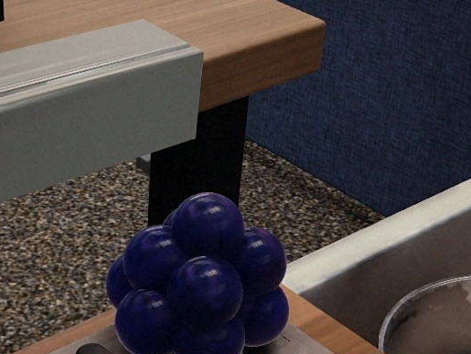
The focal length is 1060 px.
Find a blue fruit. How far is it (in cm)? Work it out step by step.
Location: (207, 267)
Edges: (122, 343), (277, 237)
Size in the image = sqrt((277 - 122)**2 + (343 - 237)**2) = 188 px
Physical size ~ 4.5 cm
Depth = focal length * physical size / size in the image = 1060 * 4.5 / 188 = 25.4 cm
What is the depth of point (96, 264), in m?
1.247
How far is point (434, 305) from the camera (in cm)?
34.5
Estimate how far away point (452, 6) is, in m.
1.130
